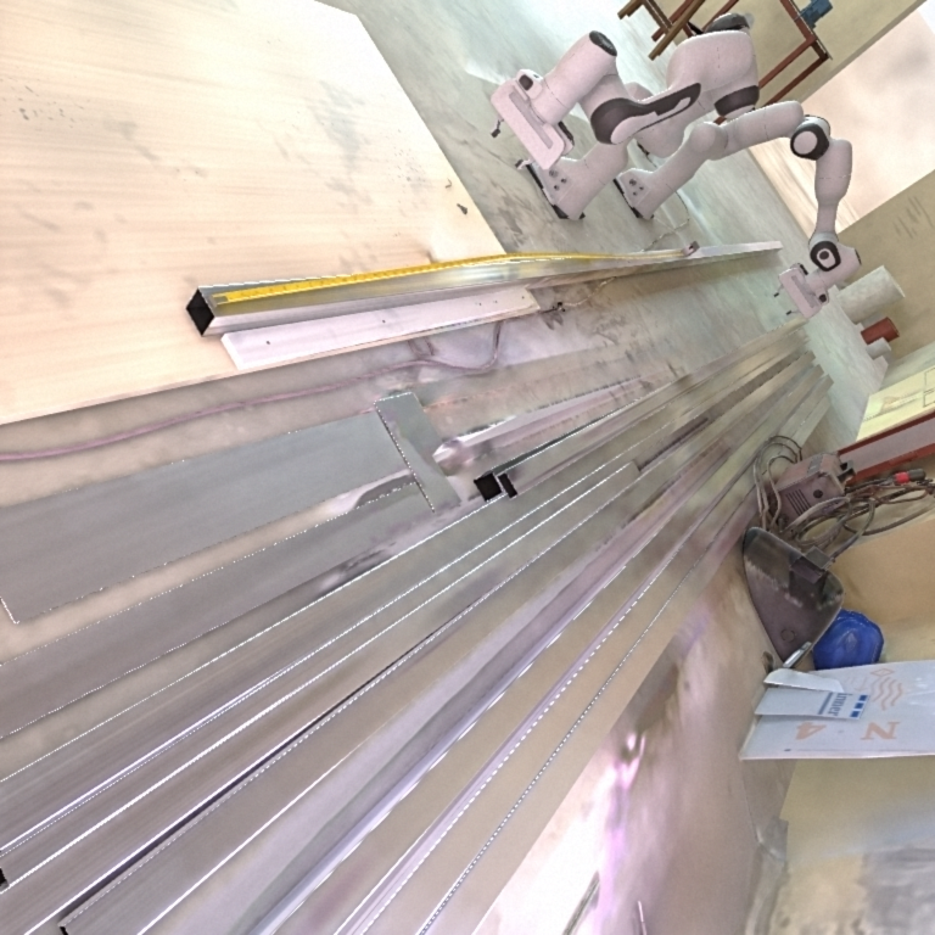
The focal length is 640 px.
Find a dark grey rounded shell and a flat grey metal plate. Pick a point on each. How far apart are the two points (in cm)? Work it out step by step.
Dark grey rounded shell: at (799, 615), depth ≈ 163.1 cm
Flat grey metal plate: at (77, 543), depth ≈ 70.3 cm
Offset across the image ≈ 130.1 cm
Depth offset = 163.1 − 70.3 = 92.8 cm
Distance = √(offset across the image² + depth offset²) = √(130.1² + 92.8²) = 159.8 cm
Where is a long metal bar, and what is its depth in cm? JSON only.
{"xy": [238, 808], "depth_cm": 67.0}
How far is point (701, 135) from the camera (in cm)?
225.0
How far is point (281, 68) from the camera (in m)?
1.341
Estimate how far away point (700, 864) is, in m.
1.125
